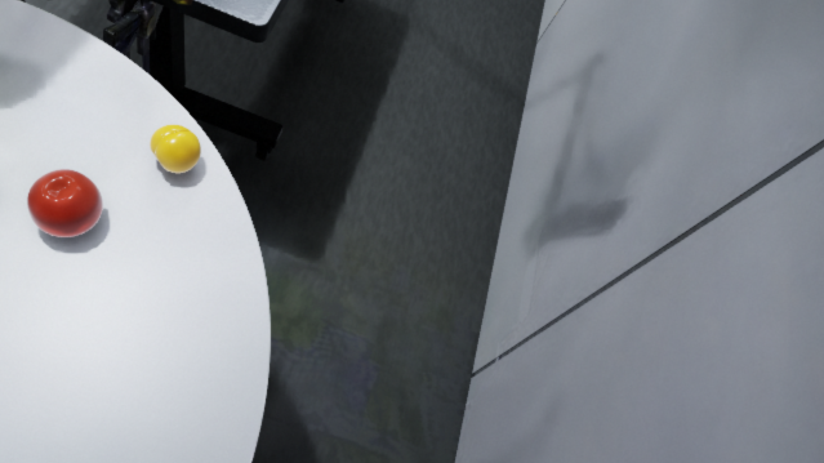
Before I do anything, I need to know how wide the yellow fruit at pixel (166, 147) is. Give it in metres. 0.061 m, roughly.
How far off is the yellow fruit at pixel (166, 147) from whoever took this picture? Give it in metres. It's about 0.770 m away.
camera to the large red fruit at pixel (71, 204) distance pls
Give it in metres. 0.694 m.
